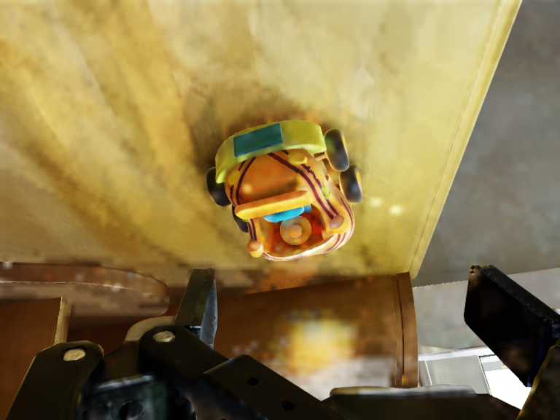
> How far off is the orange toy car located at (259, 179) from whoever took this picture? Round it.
28cm
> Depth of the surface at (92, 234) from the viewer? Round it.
40cm
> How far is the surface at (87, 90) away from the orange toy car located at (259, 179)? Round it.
11cm
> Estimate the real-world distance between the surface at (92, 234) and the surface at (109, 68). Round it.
18cm
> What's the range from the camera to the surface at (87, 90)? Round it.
27cm
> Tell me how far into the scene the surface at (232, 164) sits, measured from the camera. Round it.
29cm
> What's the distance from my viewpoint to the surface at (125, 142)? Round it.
31cm
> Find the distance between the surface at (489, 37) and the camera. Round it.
27cm
